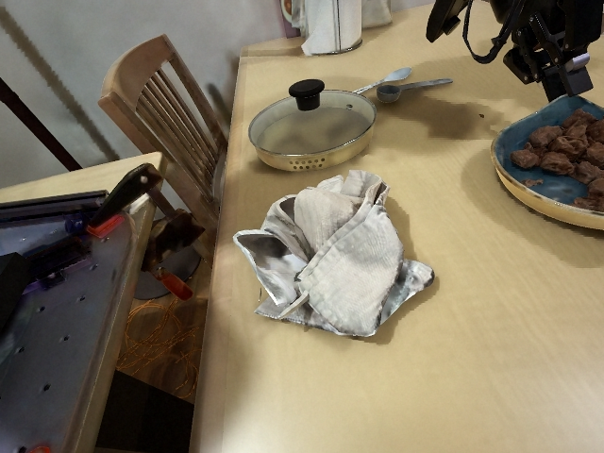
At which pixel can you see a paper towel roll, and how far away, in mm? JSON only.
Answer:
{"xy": [322, 28], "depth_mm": 684}

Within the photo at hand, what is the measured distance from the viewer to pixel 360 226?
0.707 feet

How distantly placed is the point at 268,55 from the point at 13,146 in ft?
3.60

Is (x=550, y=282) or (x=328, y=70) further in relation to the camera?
(x=328, y=70)

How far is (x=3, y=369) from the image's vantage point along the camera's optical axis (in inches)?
9.27

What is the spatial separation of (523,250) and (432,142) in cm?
20.0

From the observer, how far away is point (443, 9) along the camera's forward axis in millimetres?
349

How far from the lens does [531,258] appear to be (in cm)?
25.5

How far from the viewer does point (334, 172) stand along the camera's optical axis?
15.30 inches

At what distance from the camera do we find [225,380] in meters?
0.23

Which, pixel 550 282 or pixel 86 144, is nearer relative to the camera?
pixel 550 282

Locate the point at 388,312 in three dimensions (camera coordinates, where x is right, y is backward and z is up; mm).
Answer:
(70, -224, -70)

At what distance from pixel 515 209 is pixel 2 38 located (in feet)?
4.60

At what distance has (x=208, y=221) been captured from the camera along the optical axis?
71.5 cm

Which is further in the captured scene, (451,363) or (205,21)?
(205,21)

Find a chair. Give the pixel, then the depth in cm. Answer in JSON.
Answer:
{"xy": [153, 50], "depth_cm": 73.9}

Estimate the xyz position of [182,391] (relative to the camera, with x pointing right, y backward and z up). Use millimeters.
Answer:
(-415, -959, -572)

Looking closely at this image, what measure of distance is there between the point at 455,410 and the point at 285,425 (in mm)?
119

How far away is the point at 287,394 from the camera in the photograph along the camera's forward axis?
0.21 m

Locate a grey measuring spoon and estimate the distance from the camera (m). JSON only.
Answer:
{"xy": [385, 90], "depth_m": 0.511}

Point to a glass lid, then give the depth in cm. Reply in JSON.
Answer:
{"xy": [284, 132], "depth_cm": 39.9}
